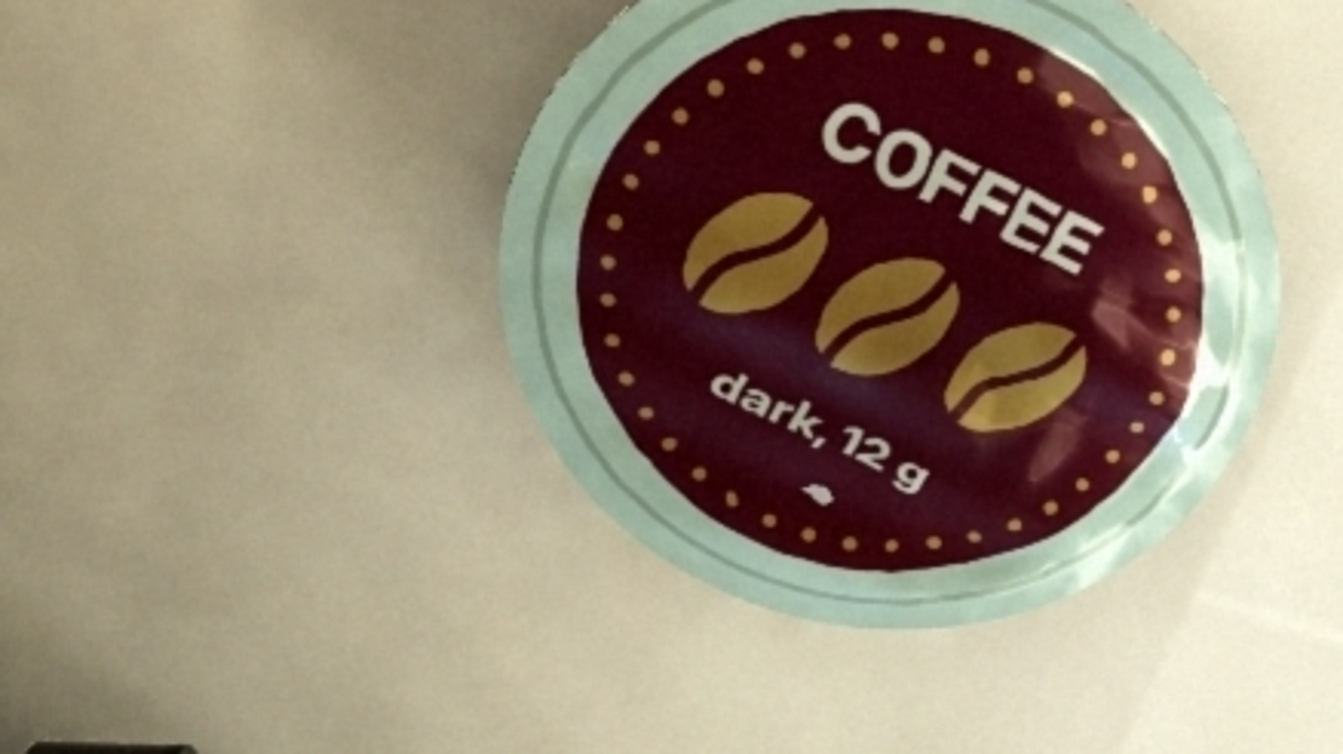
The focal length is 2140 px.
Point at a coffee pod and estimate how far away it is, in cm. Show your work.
Location: (841, 357)
Endpoints: (593, 499), (1186, 54)
Apparent span = √((1186 - 593)² + (499 - 54)²) = 741 px
True span ≈ 5.0 cm
Depth = focal length · true span / apparent span = 2140 · 5.0 / 741 = 14.4 cm
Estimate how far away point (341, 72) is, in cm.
18.0
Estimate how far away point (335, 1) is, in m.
0.178
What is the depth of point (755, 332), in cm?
14.0
